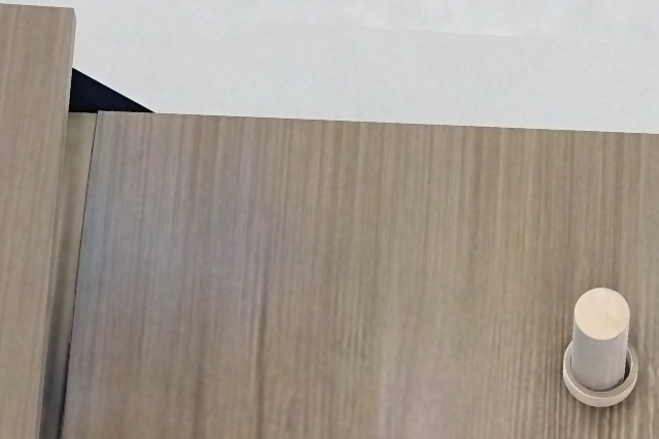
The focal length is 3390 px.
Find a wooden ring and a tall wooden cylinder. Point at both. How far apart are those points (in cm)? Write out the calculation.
Wooden ring: pixel (582, 397), depth ≈ 185.2 cm
Tall wooden cylinder: pixel (599, 348), depth ≈ 179.1 cm
Offset in the image plane ≈ 3.2 cm
Depth offset = 185.2 - 179.1 = 6.1 cm
Total distance = √(offset in the image plane² + depth offset²) = √(3.2² + 6.1²) = 6.9 cm
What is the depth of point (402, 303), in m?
1.883
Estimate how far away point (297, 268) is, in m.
1.891
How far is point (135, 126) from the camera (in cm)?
192.5
